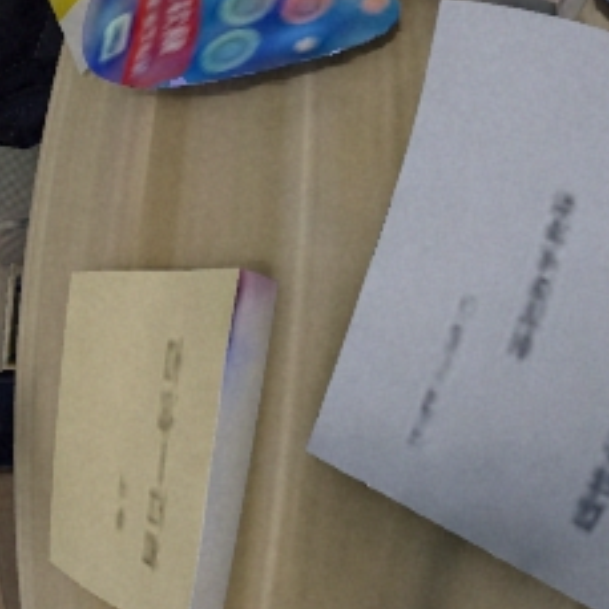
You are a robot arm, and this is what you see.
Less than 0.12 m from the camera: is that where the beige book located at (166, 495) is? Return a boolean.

False

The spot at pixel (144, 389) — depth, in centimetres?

22.7 cm

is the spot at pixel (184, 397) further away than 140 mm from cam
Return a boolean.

True

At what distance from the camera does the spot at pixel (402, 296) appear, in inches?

6.8 in

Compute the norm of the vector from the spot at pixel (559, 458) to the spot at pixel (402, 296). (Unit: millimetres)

79 mm

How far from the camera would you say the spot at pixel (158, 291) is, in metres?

0.230 m

